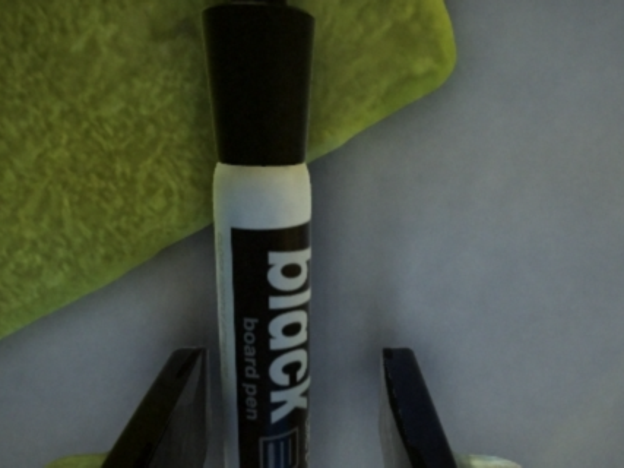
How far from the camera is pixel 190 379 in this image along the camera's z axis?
0.259ft

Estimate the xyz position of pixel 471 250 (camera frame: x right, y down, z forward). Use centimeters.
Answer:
(3.5, 0.4, 9.0)

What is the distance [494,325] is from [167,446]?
0.233 feet

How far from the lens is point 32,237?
0.086 meters

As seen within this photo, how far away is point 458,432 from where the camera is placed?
0.100 m

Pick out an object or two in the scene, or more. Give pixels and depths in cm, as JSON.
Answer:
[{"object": "black whiteboard marker", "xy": [269, 373], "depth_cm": 7.5}]

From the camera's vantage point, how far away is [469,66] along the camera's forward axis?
3.20 inches

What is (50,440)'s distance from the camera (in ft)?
0.334

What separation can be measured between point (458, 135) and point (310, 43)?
37mm

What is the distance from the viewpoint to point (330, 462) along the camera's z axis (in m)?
0.103

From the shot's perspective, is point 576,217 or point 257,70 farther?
point 576,217

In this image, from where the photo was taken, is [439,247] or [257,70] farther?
[439,247]

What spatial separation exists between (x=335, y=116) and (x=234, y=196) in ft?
0.089

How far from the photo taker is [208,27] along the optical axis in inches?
2.46

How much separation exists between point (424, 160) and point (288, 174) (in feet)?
0.108

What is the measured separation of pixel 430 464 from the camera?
0.058m

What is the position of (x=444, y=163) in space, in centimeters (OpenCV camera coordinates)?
(2.8, -1.5, 8.6)
